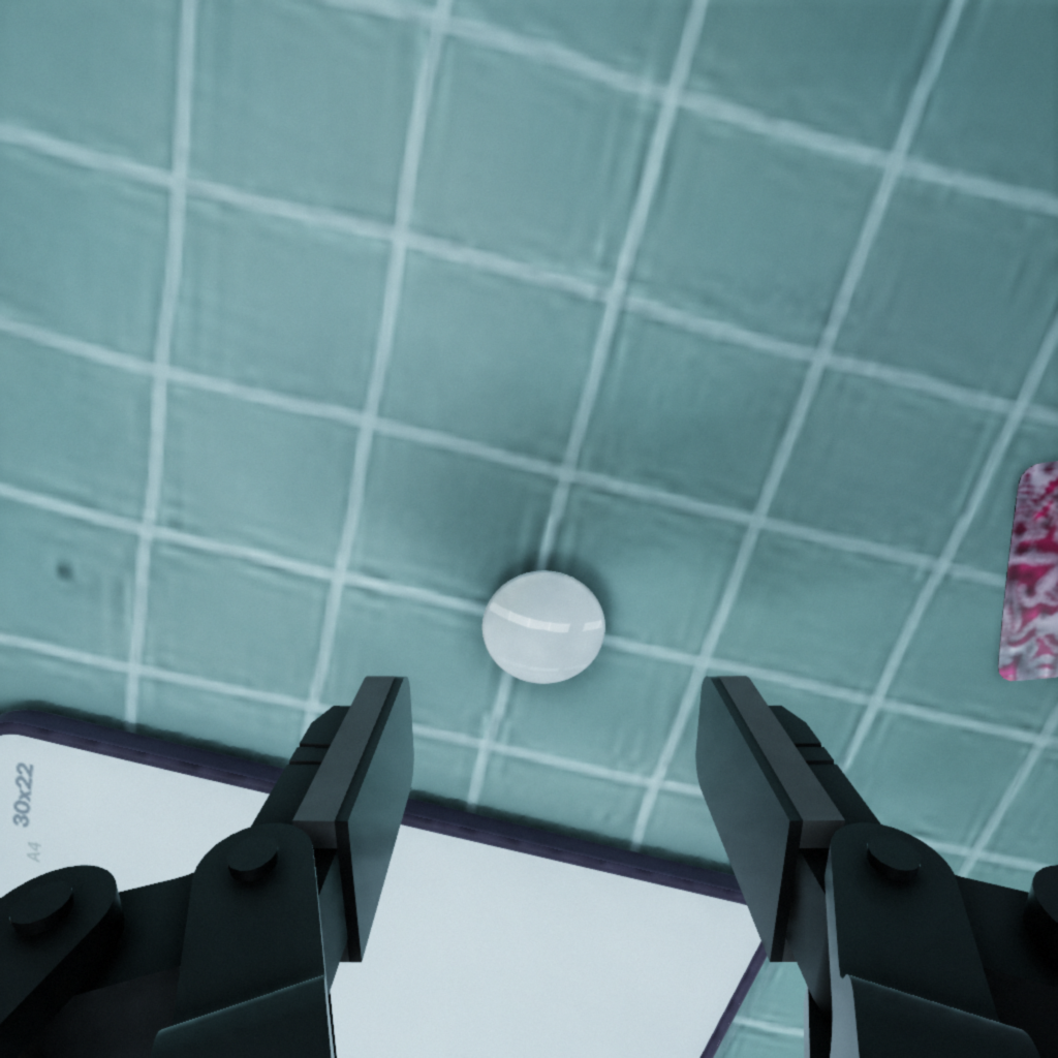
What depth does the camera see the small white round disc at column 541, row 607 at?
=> 149 millimetres or so.
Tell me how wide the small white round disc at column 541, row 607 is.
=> Just about 29 millimetres.
